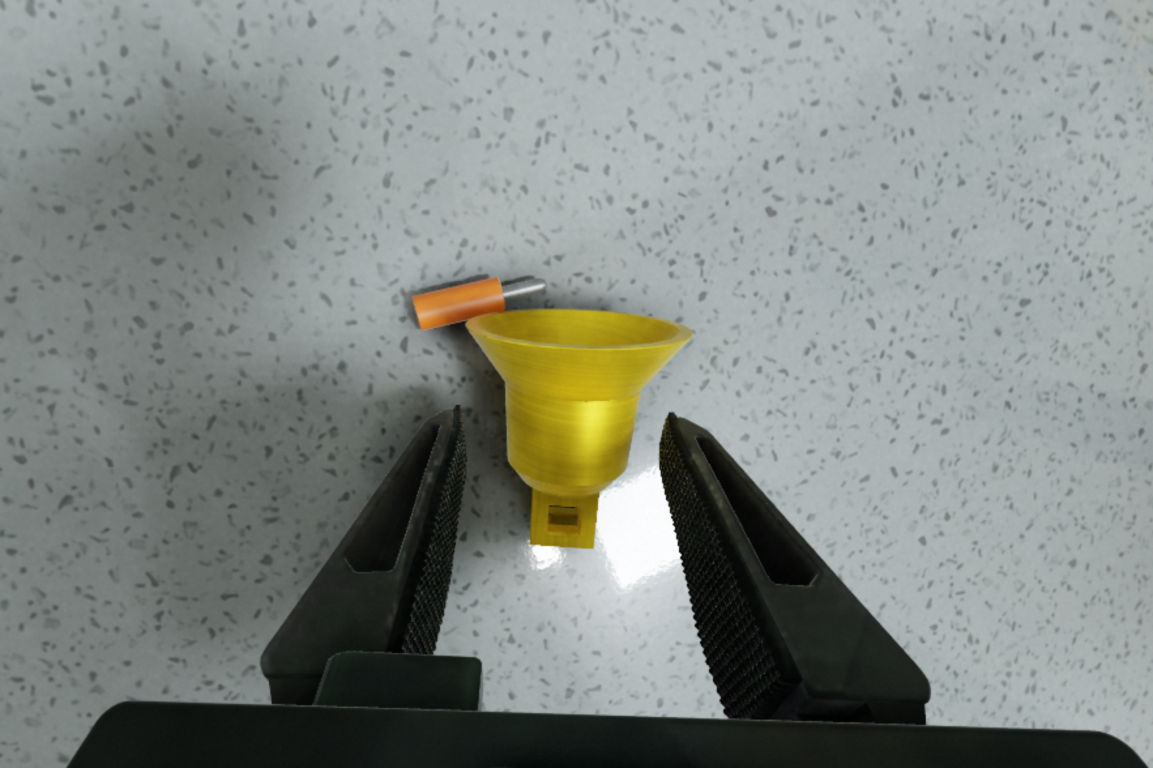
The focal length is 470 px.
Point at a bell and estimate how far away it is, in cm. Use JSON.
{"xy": [554, 365], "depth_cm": 9.5}
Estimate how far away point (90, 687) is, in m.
0.139
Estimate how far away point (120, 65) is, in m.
0.119
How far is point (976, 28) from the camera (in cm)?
14.2
